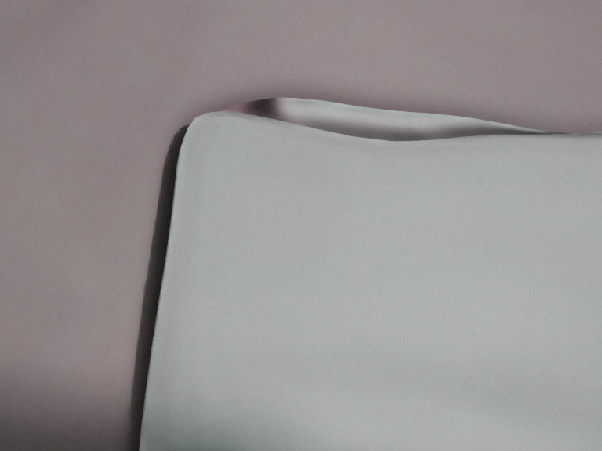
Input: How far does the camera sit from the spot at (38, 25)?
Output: ~17.7 centimetres.
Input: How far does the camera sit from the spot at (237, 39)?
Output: ~18.5 centimetres.
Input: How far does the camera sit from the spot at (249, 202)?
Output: ~16.2 centimetres.
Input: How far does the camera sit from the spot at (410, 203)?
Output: ~16.4 centimetres.
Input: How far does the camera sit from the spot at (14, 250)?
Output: ~17.0 centimetres.
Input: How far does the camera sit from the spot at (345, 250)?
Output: ~16.0 centimetres.
